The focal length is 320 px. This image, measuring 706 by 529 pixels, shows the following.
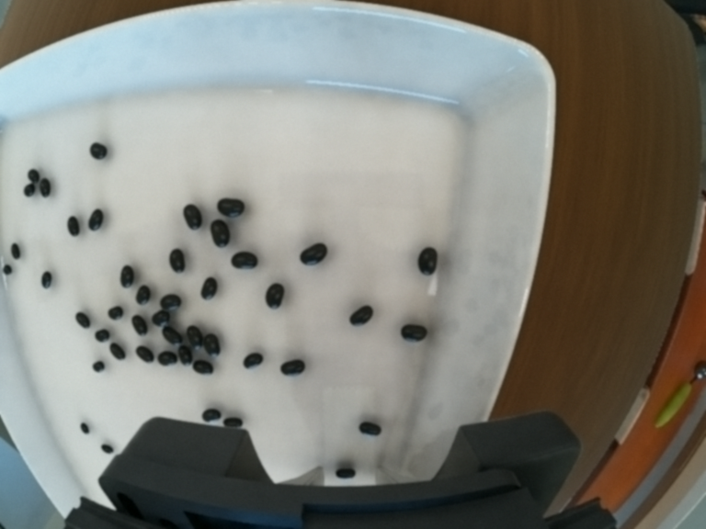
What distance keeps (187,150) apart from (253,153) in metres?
0.025

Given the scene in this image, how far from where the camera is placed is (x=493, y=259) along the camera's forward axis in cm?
9.1

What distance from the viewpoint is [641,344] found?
0.129m

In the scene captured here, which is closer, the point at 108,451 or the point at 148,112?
the point at 148,112

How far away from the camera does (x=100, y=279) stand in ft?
0.353

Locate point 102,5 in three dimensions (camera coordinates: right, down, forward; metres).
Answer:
(-0.117, -0.122, 0.079)

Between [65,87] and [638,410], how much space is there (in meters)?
0.761

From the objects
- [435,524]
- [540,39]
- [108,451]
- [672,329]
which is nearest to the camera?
[435,524]

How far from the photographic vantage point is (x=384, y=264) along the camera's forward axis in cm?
11.0

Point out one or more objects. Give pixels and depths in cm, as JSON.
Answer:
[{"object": "black bean", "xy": [413, 331], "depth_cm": 11.0}, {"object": "green tapered rod", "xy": [661, 420], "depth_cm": 35.1}]

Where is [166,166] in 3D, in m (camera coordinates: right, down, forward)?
(-0.068, -0.036, 0.099)

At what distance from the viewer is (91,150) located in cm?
9.0

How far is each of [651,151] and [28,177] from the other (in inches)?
11.93

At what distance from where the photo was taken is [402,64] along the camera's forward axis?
0.081 meters

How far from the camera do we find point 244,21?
0.065 meters

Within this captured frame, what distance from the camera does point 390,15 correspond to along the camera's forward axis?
0.206 feet

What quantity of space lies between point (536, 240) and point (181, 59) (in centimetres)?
12.2

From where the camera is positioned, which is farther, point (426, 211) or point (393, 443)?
point (393, 443)
